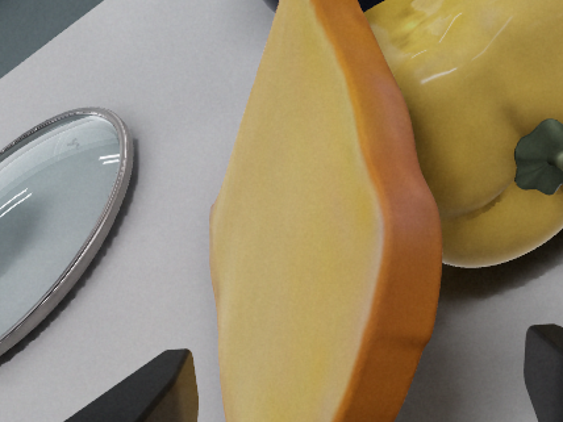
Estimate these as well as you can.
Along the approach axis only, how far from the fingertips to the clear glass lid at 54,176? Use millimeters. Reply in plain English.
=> Only counting the approach direction, the clear glass lid at 54,176 is forward of the fingertip plane by 231 millimeters.
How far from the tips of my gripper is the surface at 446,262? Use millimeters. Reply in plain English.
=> The separation between the fingertips and the surface at 446,262 measures 76 millimeters.
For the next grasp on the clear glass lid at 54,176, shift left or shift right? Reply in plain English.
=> The lateral correction needed for the clear glass lid at 54,176 is to the left.
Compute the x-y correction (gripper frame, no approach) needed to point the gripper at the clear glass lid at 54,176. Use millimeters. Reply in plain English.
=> The alignment correction needed for the clear glass lid at 54,176 in gripper coordinates is 123 millimeters left and 27 millimeters down.
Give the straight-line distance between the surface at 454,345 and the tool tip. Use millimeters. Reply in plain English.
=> From the end effector fingertips to the surface at 454,345 it is 82 millimeters.
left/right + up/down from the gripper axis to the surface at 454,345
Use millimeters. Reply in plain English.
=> In the gripper's frame, pointing the fingers straight at the surface at 454,345 calls for a shift of 33 millimeters right and 33 millimeters down.
